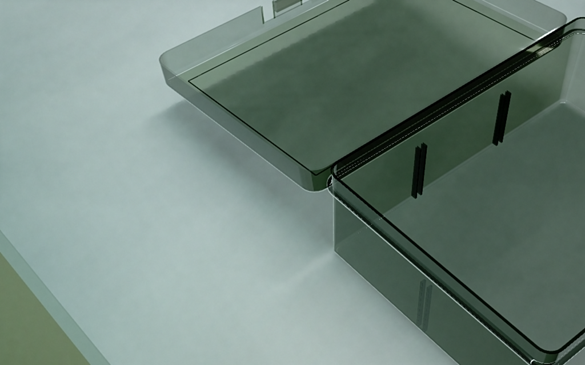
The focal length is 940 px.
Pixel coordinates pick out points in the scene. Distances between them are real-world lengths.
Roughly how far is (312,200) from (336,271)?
0.04m

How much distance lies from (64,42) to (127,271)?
6.35 inches

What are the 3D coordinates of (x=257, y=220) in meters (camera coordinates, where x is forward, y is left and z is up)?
(0.410, 0.015, -0.017)

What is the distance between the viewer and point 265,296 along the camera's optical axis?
383 millimetres

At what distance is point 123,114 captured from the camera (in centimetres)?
45.8

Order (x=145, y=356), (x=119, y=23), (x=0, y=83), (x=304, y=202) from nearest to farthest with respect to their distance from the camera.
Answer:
1. (x=145, y=356)
2. (x=304, y=202)
3. (x=0, y=83)
4. (x=119, y=23)

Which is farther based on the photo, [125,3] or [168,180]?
[125,3]

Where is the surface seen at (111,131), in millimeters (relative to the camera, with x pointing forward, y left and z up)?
(450, 86, 24)

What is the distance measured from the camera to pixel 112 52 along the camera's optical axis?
0.49 metres

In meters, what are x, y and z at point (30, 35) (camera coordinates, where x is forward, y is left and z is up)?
(0.501, 0.139, 0.078)

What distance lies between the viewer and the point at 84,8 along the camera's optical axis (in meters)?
0.52

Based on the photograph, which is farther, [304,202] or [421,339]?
[304,202]

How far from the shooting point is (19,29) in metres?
0.51

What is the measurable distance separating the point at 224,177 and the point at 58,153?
79 millimetres

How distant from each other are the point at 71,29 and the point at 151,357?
21.5 centimetres

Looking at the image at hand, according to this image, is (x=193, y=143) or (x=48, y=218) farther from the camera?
(x=193, y=143)

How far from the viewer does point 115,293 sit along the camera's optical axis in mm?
384

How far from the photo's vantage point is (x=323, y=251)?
39.9 centimetres

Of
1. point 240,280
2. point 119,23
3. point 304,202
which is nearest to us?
point 240,280

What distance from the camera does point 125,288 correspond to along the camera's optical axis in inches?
15.18

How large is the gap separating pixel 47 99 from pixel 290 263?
159 millimetres

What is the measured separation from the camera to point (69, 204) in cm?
41.7

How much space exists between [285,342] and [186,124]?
0.439 ft
